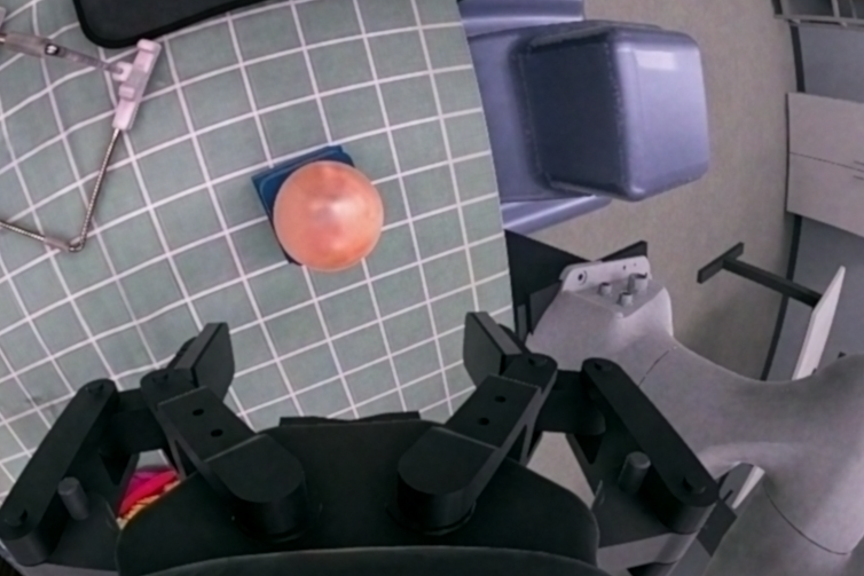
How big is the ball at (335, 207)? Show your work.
True size ≈ 5.8 cm
Opposite edges: (289, 254), (366, 177)
Size in pixels = √((366 - 289)² + (254 - 177)²) = 109 px
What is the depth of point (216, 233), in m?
0.294
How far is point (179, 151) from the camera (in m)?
0.263
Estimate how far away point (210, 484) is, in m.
0.065
